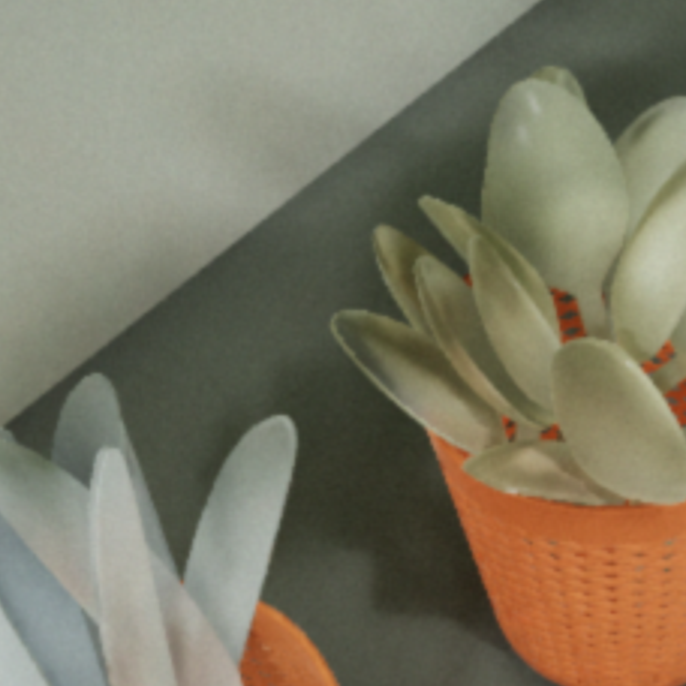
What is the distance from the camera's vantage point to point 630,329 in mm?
201

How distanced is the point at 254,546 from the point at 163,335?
10.11 inches

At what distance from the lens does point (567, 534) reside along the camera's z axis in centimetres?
18.5

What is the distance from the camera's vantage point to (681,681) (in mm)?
243

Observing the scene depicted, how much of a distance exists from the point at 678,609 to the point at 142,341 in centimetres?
27.8

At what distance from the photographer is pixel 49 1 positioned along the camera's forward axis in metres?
0.36

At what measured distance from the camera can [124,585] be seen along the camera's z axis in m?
0.15

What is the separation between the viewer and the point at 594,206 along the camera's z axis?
8.44 inches

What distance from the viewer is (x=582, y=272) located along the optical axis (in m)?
0.22

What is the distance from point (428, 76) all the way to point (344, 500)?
27.4 centimetres

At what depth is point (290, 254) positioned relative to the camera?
44.1 cm

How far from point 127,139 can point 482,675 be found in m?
0.26

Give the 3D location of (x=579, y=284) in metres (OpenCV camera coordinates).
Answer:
(0.059, -0.015, 0.226)

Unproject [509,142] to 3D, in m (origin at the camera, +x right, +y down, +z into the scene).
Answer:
(0.039, -0.045, 0.212)

